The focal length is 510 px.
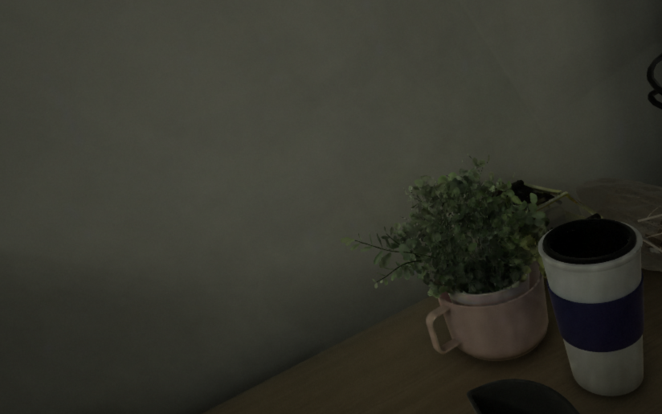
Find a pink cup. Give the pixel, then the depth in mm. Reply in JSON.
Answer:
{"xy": [514, 321], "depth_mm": 556}

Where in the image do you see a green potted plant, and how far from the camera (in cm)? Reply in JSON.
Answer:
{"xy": [500, 227], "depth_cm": 58.3}

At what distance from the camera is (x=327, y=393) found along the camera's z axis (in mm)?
640

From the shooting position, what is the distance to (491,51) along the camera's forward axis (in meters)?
0.744

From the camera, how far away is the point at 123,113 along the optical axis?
1.961ft

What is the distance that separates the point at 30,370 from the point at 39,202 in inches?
8.05

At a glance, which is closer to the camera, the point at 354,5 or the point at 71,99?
the point at 71,99

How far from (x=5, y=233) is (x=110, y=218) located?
4.22 inches

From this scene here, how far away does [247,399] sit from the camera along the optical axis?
2.228 feet

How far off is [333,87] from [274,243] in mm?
222

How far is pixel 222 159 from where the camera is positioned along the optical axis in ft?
2.126

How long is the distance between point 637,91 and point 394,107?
46.6cm

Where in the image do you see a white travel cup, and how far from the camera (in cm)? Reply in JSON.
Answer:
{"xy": [576, 250], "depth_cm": 51.5}

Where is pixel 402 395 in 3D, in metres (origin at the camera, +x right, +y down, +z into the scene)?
(0.084, 0.219, 0.594)

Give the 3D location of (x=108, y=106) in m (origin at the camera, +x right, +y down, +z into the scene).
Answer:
(-0.251, -0.113, 0.591)

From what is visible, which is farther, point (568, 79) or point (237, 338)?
point (568, 79)

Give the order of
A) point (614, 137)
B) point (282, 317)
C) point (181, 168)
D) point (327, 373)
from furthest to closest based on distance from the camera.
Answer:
point (614, 137), point (282, 317), point (327, 373), point (181, 168)

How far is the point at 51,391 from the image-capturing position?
64.1cm

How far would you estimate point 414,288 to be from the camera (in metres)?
0.793

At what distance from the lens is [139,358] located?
2.198ft
